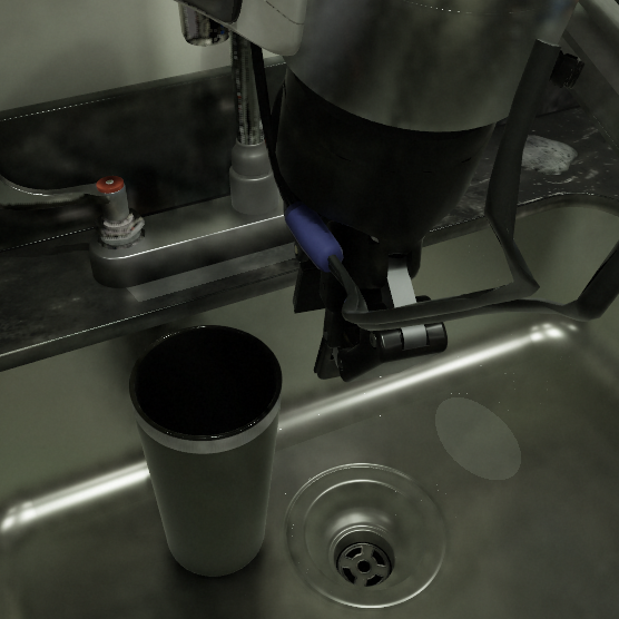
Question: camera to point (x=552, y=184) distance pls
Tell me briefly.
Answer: Estimated at 0.595 metres.

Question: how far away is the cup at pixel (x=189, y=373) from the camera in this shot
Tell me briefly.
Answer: 0.463 metres from the camera.

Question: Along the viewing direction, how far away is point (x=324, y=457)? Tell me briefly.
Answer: Roughly 0.576 metres from the viewpoint.

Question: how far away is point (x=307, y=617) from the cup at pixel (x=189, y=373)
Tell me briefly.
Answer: roughly 0.176 metres

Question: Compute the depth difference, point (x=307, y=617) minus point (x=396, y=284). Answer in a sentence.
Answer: It's 0.204 metres farther away.

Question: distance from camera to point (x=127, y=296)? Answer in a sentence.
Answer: It's about 0.498 metres away.

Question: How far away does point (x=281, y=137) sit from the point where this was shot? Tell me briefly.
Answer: 0.264 metres.

